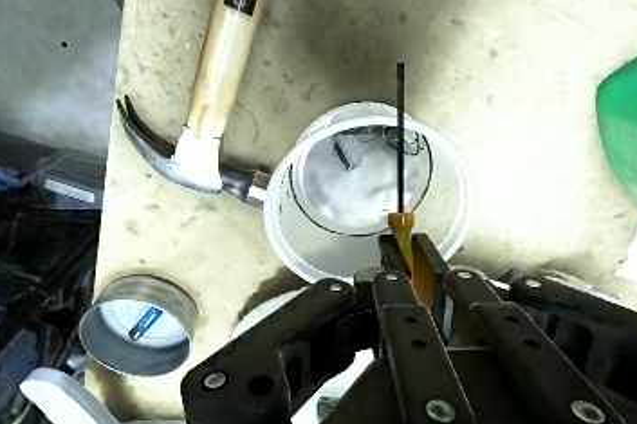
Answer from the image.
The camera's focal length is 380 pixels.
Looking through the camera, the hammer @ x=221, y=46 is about 21 centimetres away.
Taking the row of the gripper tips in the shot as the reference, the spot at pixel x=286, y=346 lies below it.
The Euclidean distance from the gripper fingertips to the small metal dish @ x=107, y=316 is 28 centimetres.
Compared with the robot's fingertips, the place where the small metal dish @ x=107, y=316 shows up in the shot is lower.
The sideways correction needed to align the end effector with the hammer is 9 centimetres to the left.
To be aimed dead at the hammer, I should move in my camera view up.
